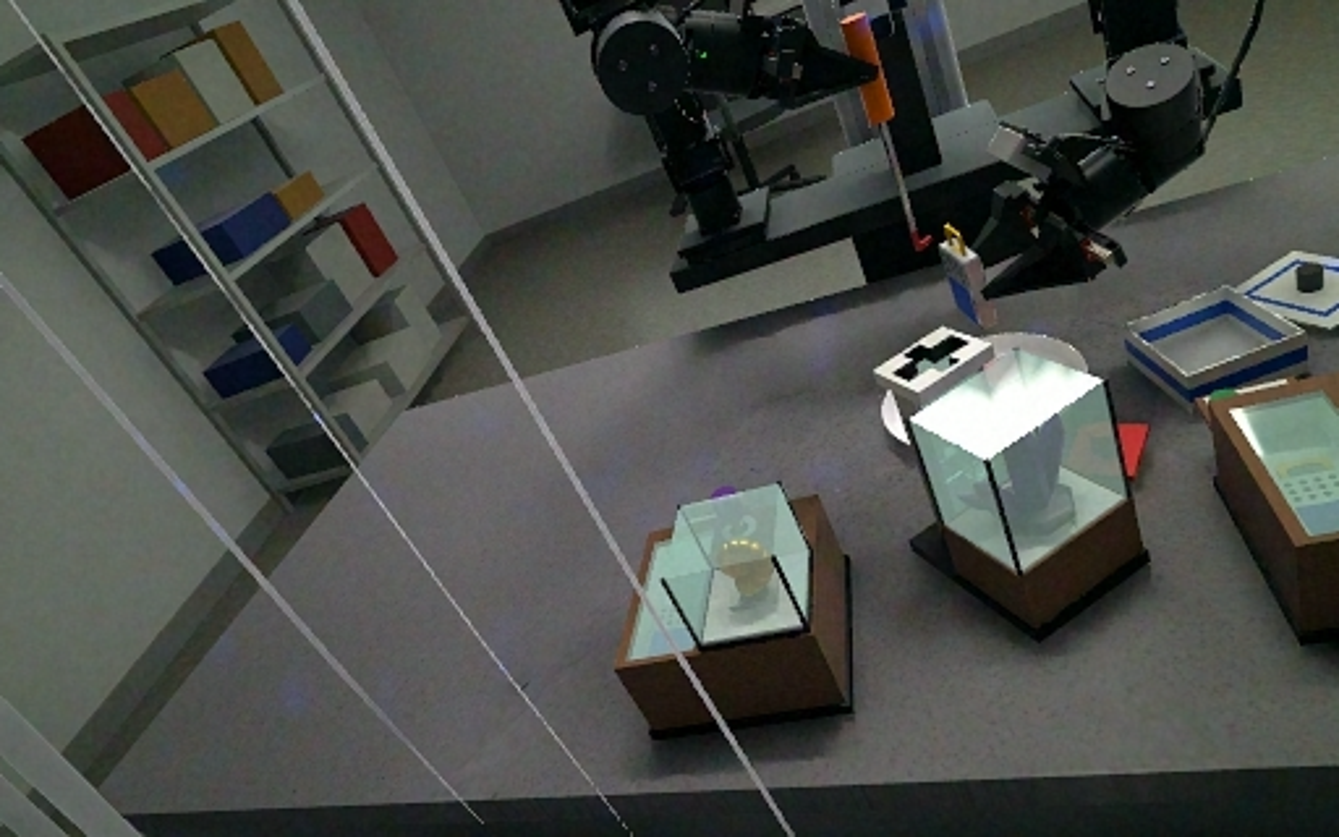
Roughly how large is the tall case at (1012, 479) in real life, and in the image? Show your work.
Actual span ~ 20.8 cm
Opposite edges: (980, 340), (1049, 635)
Span in pixels = sqrt((1049 - 980)**2 + (635 - 340)**2) = 303 px
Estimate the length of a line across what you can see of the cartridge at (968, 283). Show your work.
Actual span ~ 9.4 cm
Opposite edges: (951, 227), (982, 329)
Span in pixels = sqrt((982 - 951)**2 + (329 - 227)**2) = 107 px
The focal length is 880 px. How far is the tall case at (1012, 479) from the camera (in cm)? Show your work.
Depth = focal length * actual span / span in pixels = 880 * 20.8 / 303 = 60.4 cm
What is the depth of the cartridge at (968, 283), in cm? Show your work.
Depth = focal length * actual span / span in pixels = 880 * 9.4 / 107 = 77.3 cm
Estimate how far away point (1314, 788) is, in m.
0.487
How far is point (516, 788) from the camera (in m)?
0.698
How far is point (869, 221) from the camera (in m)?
1.081
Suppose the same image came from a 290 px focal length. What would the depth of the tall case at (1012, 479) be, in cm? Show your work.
Depth = focal length * actual span / span in pixels = 290 * 20.8 / 303 = 19.9 cm
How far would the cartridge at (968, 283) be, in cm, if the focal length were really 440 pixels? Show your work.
Depth = focal length * actual span / span in pixels = 440 * 9.4 / 107 = 38.7 cm
